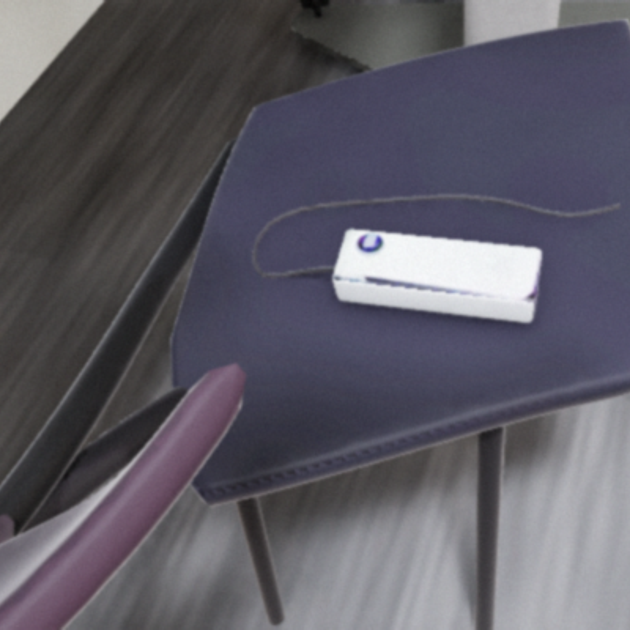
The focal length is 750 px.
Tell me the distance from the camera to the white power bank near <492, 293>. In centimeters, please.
About 55.2 cm.

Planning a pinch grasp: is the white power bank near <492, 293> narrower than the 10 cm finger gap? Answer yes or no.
Yes.

